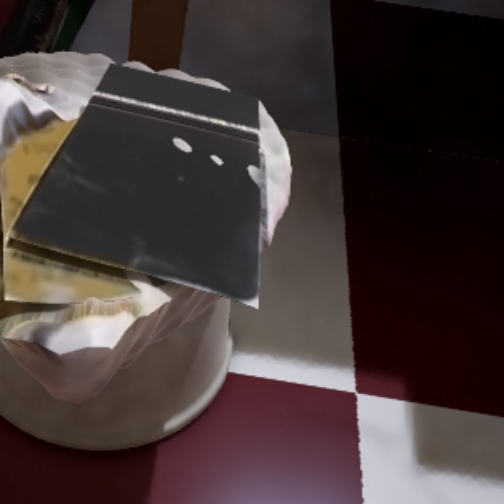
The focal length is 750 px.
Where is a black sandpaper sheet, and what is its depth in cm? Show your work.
Position in the image: (181, 224)
Endpoints: (58, 147), (261, 204)
Span in the image = sqrt((261 - 58)^2 + (204 - 147)^2) = 211 px
Physical span: about 11.7 cm
Depth = focal length * physical span / span in the image = 750 * 11.7 / 211 = 41.6 cm
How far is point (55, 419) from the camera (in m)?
0.55
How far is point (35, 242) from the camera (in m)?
0.37
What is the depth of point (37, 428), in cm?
55.6
